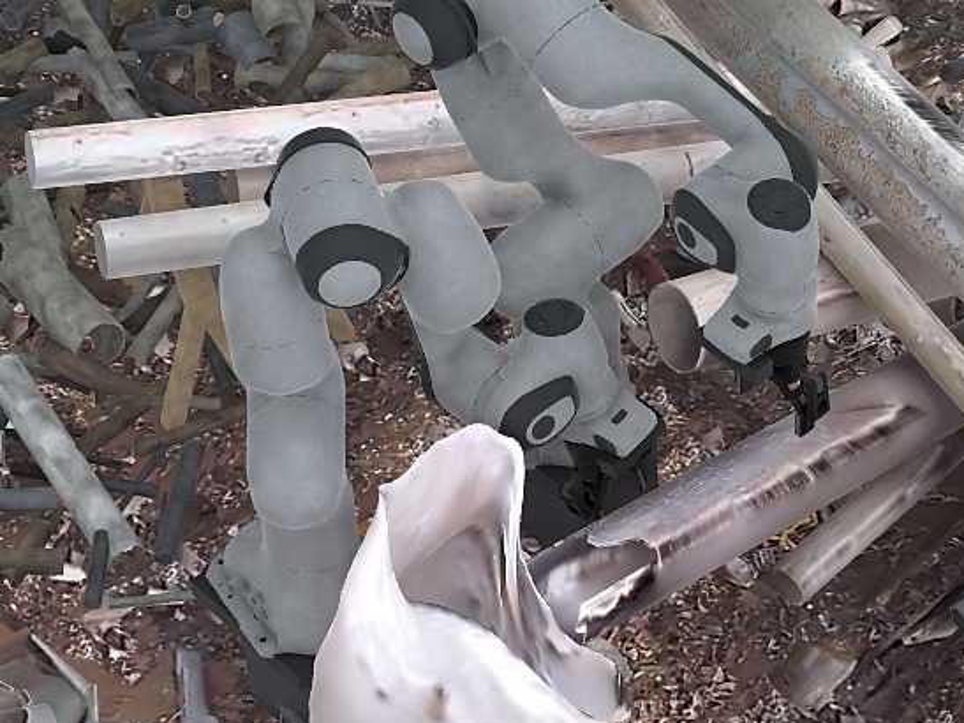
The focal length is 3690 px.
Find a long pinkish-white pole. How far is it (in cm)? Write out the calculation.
Position in the image: (69, 161)
Opposite edges: (241, 109), (246, 167)
Size in the image = sqrt((246 - 241)**2 + (167 - 109)**2) = 58 px
Actual size ~ 7.4 cm
Distance = focal length * actual size / size in the image = 3690 * 7.4 / 58 = 470.8 cm
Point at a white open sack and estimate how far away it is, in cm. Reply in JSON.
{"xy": [427, 626], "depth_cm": 400.7}
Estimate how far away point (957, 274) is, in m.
4.25
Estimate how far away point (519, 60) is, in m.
4.26
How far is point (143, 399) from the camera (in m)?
4.82
